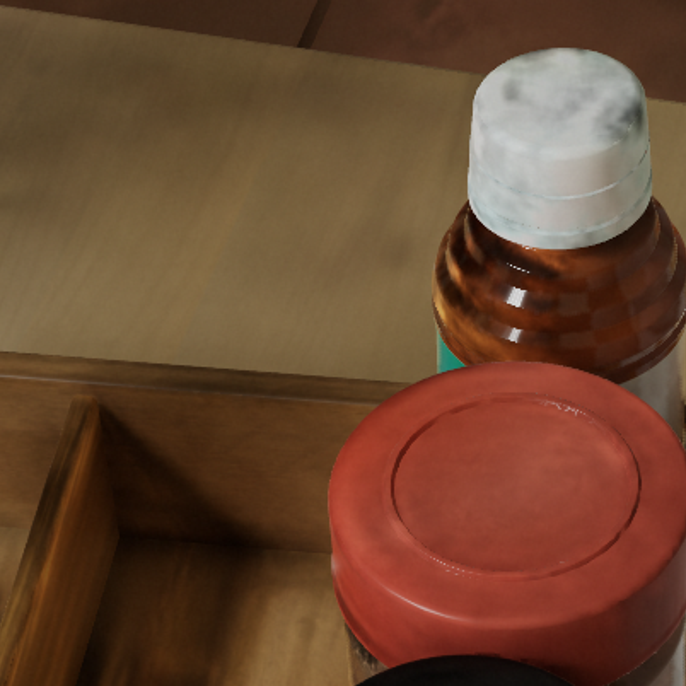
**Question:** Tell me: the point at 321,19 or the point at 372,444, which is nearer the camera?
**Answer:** Looking at the point at 321,19 and the point at 372,444, the camera sits closer to the point at 372,444.

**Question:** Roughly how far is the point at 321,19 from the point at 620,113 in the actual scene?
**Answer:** The distance separating the point at 321,19 and the point at 620,113 is roughly 172.1 centimeters.

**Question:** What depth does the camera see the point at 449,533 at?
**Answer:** The photo places the point at 449,533 at a depth of 52.1 centimeters.

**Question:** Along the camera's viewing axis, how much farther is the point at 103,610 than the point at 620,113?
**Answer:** From the viewpoint, the point at 103,610 is farther than the point at 620,113 by approximately 12.6 centimeters.

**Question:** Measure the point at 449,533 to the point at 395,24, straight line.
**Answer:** The distance from the point at 449,533 to the point at 395,24 is 174.2 centimeters.

